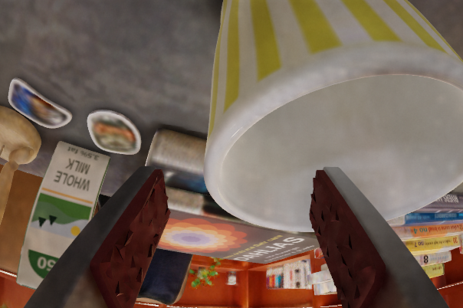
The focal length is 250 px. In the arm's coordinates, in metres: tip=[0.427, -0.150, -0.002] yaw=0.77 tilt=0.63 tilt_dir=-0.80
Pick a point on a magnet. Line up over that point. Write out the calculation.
Magnet: at (18, 101)
Spot straight below the gripper: (239, 44)
Error right in the image ~ -0.172 m
Error up in the image ~ -0.022 m
Image right, in the arm's axes = (cos(yaw), sin(yaw)) = (cos(0.77), sin(0.77)) = (0.718, 0.696)
Image up, in the arm's axes = (-sin(yaw), cos(yaw)) = (-0.696, 0.718)
Move = error right * image right + error up * image up = -0.172 * (0.718, 0.696) + (-0.022) * (-0.696, 0.718) = (-0.108, -0.136) m
Target = tip + move = (0.427, -0.150) + (-0.108, -0.136) = (0.319, -0.286) m
Length of the move = sqrt((-0.108)**2 + (-0.136)**2) = 0.174 m
Lined up before moving (within 0.02 m)? 0.174 >= 0.02, so no
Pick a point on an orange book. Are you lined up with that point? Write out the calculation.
Orange book: at (437, 231)
Spot straight below the gripper: (239, 44)
Error right in the image ~ 0.289 m
Error up in the image ~ -0.219 m
Image right, in the arm's axes = (cos(yaw), sin(yaw)) = (cos(0.77), sin(0.77)) = (0.718, 0.696)
Image up, in the arm's axes = (-sin(yaw), cos(yaw)) = (-0.696, 0.718)
Move = error right * image right + error up * image up = 0.289 * (0.718, 0.696) + (-0.219) * (-0.696, 0.718) = (0.360, 0.044) m
Target = tip + move = (0.427, -0.150) + (0.360, 0.044) = (0.787, -0.106) m
Length of the move = sqrt(0.360**2 + 0.044**2) = 0.363 m
Lined up (within 0.02 m)? 0.363 >= 0.02, so no
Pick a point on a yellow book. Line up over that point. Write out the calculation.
Yellow book: at (430, 247)
Spot straight below the gripper: (239, 44)
Error right in the image ~ 0.279 m
Error up in the image ~ -0.232 m
Image right, in the arm's axes = (cos(yaw), sin(yaw)) = (cos(0.77), sin(0.77)) = (0.718, 0.696)
Image up, in the arm's axes = (-sin(yaw), cos(yaw)) = (-0.696, 0.718)
Move = error right * image right + error up * image up = 0.279 * (0.718, 0.696) + (-0.232) * (-0.696, 0.718) = (0.362, 0.028) m
Target = tip + move = (0.427, -0.150) + (0.362, 0.028) = (0.789, -0.122) m
Length of the move = sqrt(0.362**2 + 0.028**2) = 0.363 m
Lined up before moving (within 0.02 m)? 0.363 >= 0.02, so no
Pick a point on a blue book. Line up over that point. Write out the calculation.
Blue book: at (444, 217)
Spot straight below the gripper: (239, 44)
Error right in the image ~ 0.301 m
Error up in the image ~ -0.207 m
Image right, in the arm's axes = (cos(yaw), sin(yaw)) = (cos(0.77), sin(0.77)) = (0.718, 0.696)
Image up, in the arm's axes = (-sin(yaw), cos(yaw)) = (-0.696, 0.718)
Move = error right * image right + error up * image up = 0.301 * (0.718, 0.696) + (-0.207) * (-0.696, 0.718) = (0.360, 0.061) m
Target = tip + move = (0.427, -0.150) + (0.360, 0.061) = (0.787, -0.089) m
Length of the move = sqrt(0.360**2 + 0.061**2) = 0.365 m
Lined up before moving (within 0.02 m)? 0.365 >= 0.02, so no
